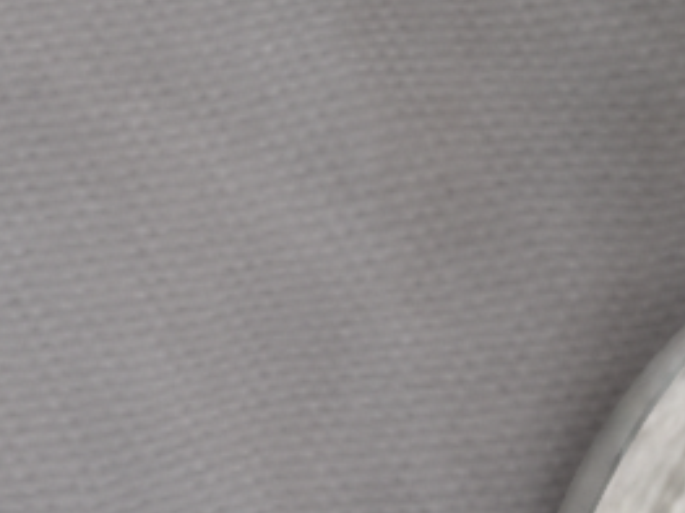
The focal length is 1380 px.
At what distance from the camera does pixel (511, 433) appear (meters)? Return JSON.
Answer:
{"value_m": 0.154}
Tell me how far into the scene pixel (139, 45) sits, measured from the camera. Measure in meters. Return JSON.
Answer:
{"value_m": 0.164}
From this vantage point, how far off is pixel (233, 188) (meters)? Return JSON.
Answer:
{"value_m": 0.161}
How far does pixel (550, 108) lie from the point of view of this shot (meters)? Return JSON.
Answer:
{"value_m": 0.158}
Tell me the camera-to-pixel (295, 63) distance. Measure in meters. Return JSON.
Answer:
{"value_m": 0.162}
